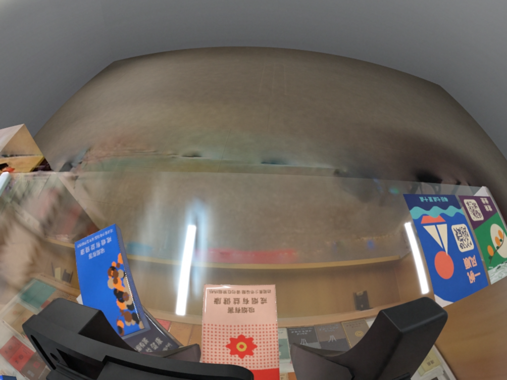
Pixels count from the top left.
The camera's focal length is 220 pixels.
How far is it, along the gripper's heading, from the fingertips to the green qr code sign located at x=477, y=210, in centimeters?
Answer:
About 8.9cm.
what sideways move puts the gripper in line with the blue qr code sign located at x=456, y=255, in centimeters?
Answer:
Around 25.2cm right.
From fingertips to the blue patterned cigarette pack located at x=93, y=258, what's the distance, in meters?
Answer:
0.147m away.
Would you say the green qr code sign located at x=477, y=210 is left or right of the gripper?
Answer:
From what I can see, right.
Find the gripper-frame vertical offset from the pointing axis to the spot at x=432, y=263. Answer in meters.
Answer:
Shift 0.024m up.
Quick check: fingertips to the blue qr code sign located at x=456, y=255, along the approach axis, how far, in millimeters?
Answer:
46mm ahead.
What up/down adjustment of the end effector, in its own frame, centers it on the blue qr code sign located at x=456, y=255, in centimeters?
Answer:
Shift 2.5cm up.
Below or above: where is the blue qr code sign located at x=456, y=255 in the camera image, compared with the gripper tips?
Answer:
The blue qr code sign located at x=456, y=255 appears above the gripper tips in the camera image.
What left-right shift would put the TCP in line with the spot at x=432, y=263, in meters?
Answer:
Roughly 0.202m right.
